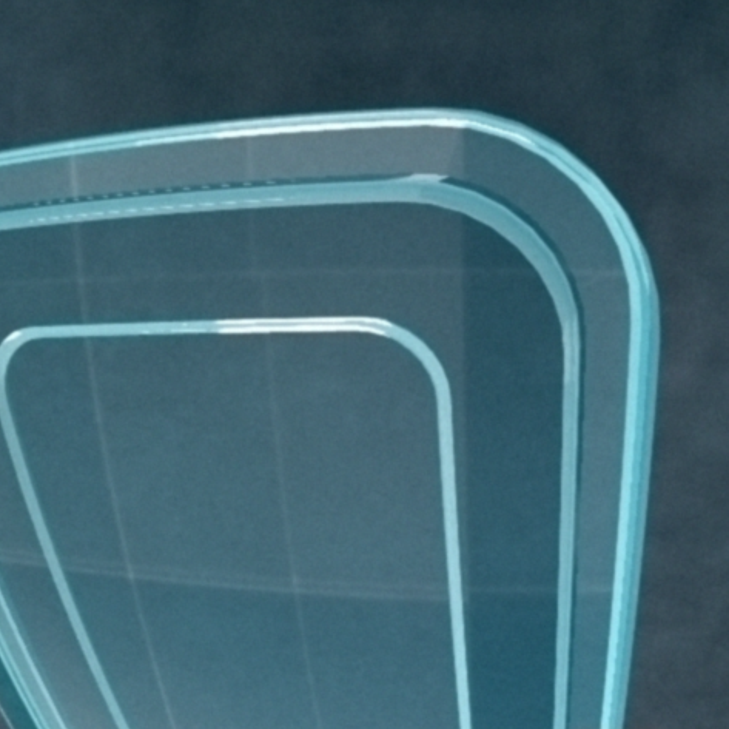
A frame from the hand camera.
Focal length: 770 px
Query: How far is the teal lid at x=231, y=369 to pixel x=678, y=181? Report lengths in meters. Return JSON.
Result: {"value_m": 0.079}
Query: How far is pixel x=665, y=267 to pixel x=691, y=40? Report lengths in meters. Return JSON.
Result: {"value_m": 0.040}
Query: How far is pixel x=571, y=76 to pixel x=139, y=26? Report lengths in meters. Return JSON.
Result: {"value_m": 0.074}
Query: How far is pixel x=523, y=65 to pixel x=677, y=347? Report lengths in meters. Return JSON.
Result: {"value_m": 0.059}
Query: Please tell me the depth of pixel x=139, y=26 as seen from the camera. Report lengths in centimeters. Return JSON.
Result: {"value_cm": 12.1}
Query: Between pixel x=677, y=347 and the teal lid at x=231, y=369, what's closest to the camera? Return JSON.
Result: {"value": "teal lid at x=231, y=369"}
